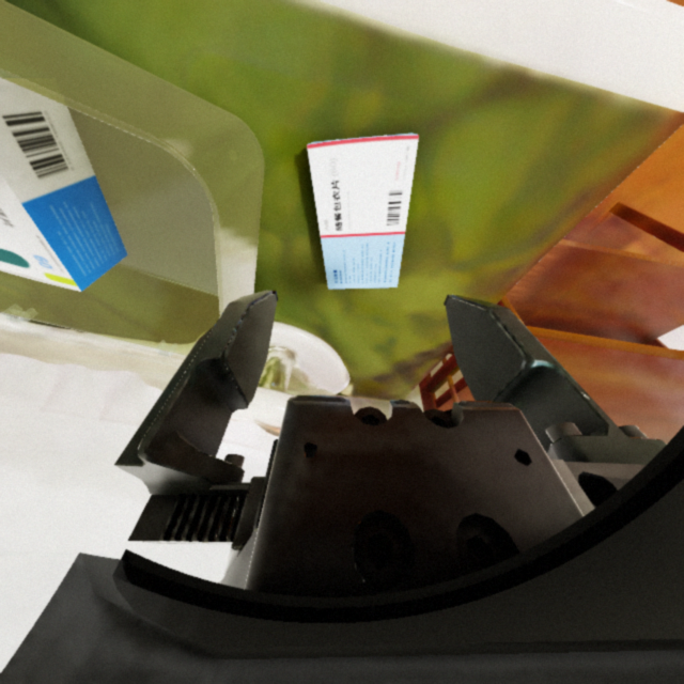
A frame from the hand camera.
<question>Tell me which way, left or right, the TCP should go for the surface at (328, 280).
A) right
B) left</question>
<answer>B) left</answer>
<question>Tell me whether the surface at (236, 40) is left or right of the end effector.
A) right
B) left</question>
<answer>B) left</answer>
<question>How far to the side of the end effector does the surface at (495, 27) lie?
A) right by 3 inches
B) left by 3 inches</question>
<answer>A) right by 3 inches</answer>
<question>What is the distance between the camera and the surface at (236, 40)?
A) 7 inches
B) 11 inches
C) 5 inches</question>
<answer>C) 5 inches</answer>
